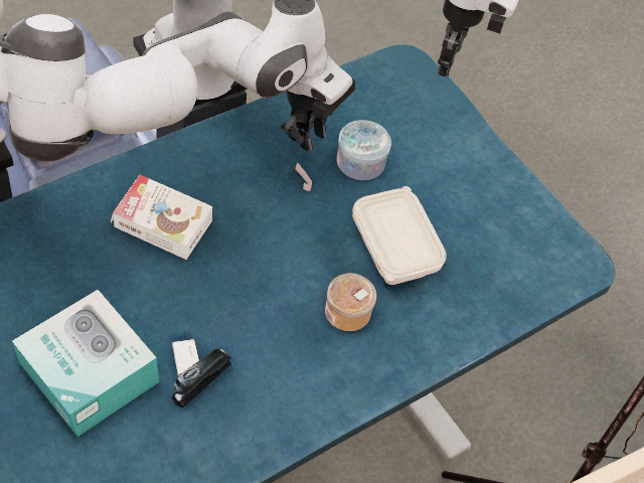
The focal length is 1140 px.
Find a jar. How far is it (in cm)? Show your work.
Location: (336, 321)
Edge pixels: (325, 313), (367, 323)
Apparent size = √((367 − 325)² + (323 − 313)²) = 43 px
Real size ≈ 7.6 cm
Distance = focal length × real size ÷ apparent size = 1140 × 7.6 ÷ 43 = 201.5 cm
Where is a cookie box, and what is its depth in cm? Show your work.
Location: (168, 226)
Edge pixels: (122, 198), (203, 234)
Apparent size = √((203 − 122)² + (234 − 198)²) = 89 px
Real size ≈ 15.9 cm
Distance = focal length × real size ÷ apparent size = 1140 × 15.9 ÷ 89 = 203.7 cm
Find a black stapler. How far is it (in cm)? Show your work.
Location: (202, 375)
Edge pixels: (172, 399), (225, 352)
Apparent size = √((225 − 172)² + (399 − 352)²) = 71 px
Real size ≈ 11.7 cm
Distance = focal length × real size ÷ apparent size = 1140 × 11.7 ÷ 71 = 187.9 cm
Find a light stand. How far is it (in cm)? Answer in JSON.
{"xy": [595, 450], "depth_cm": 199.3}
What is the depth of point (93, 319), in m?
1.867
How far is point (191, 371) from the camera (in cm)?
186.0
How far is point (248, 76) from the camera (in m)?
1.882
